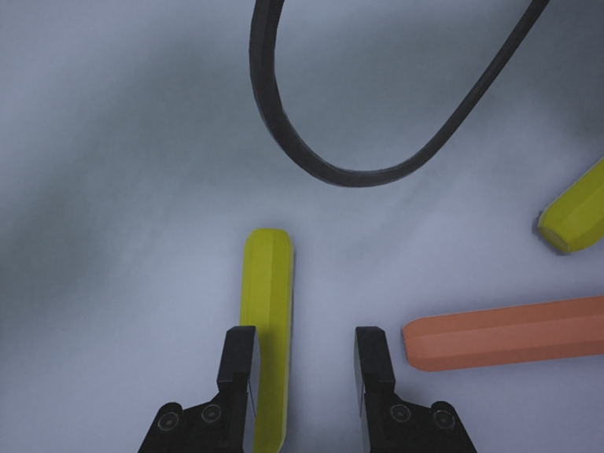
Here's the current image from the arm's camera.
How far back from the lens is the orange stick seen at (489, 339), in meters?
I'd estimate 0.150 meters.
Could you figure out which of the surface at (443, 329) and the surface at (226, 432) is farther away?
the surface at (443, 329)
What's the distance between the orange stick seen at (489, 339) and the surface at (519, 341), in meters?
I get 0.009 meters.
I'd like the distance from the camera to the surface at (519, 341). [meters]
The depth is 0.148 meters.
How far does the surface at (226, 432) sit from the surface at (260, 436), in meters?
It comes to 0.059 meters.
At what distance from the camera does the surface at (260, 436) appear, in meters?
The depth is 0.159 meters.
